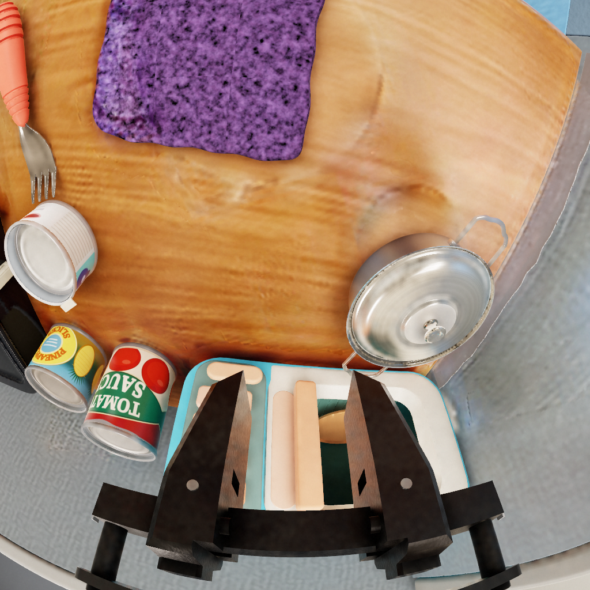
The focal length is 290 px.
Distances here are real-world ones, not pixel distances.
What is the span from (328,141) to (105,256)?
0.161 metres

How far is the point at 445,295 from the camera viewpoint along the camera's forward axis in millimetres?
151

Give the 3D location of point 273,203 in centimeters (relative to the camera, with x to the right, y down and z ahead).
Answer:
(-1.2, -5.0, 15.5)

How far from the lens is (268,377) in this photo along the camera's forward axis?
0.747 ft

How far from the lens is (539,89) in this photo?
0.100 metres

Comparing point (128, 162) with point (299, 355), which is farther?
point (299, 355)

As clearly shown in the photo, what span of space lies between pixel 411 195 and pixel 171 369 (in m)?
0.232

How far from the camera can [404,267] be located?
0.145 metres

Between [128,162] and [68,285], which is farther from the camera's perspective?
[68,285]

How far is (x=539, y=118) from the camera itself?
0.112 meters

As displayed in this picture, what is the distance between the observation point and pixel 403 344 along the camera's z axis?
6.96 inches

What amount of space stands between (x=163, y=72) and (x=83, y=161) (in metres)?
0.073

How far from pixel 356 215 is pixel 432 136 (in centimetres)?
6.3

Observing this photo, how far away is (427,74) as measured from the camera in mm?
108

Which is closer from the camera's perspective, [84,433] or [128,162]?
[128,162]

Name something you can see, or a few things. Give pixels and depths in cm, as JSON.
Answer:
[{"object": "pineapple can", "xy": [75, 381], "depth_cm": 19.0}, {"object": "fork", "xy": [42, 154], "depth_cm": 11.9}, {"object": "silver pot", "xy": [424, 241], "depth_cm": 15.5}, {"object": "tomato sauce can", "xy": [132, 379], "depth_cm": 20.0}, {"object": "silver lid", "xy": [434, 309], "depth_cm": 15.5}]

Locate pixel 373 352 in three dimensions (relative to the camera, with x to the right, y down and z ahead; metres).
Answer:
(0.053, 0.040, 0.194)

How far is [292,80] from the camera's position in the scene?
10.9cm
